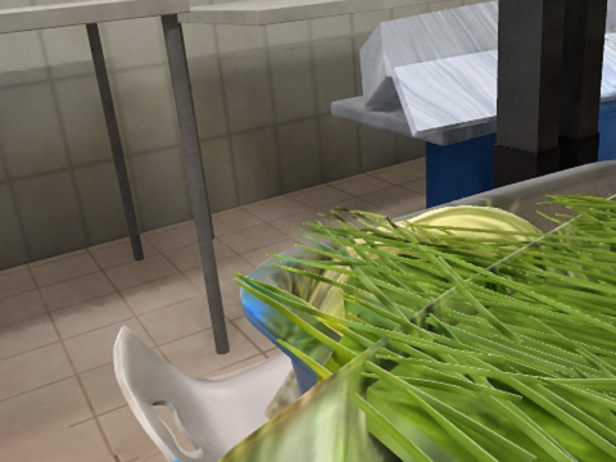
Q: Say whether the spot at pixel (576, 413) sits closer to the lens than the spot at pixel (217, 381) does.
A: yes
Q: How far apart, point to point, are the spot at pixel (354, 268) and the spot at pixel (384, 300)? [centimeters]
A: ~3.1 cm
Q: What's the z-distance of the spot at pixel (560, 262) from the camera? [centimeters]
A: ~28.8 cm
